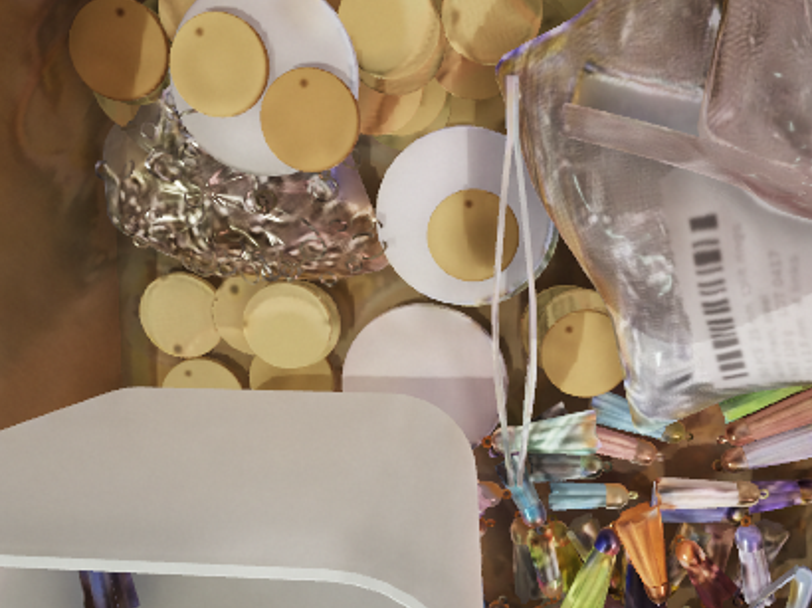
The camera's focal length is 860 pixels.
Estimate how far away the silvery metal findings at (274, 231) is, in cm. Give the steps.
Real span ≈ 4.6 cm
Endpoints: (214, 245), (373, 210)
Span in the image = sqrt((373 - 214)^2 + (245 - 210)^2) = 163 px
Depth = focal length * real span / span in the image = 860 * 4.6 / 163 = 24.3 cm
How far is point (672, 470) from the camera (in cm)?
27.1
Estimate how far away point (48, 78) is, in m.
0.227
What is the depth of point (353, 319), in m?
0.263
